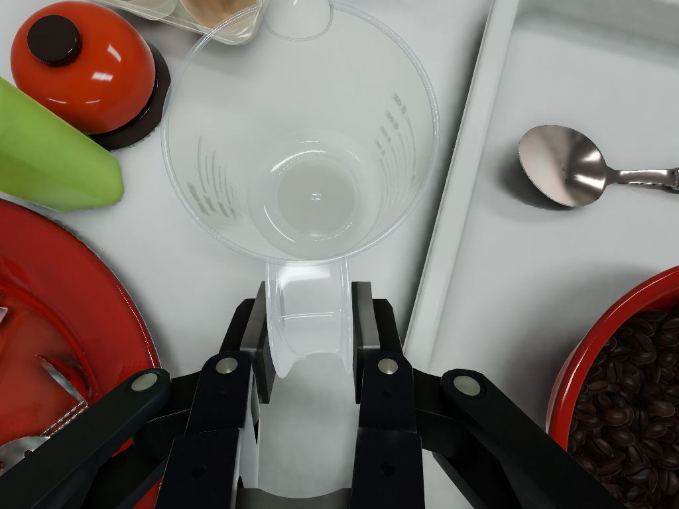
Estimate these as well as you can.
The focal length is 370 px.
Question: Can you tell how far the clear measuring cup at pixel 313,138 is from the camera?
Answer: 7.7 in or so.

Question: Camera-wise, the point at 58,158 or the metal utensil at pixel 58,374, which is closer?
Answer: the point at 58,158

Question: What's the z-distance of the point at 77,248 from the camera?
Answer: 7.0 in.

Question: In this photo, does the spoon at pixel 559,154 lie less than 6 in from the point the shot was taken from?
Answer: No

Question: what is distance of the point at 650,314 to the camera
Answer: It's roughly 6.4 in from the lens.

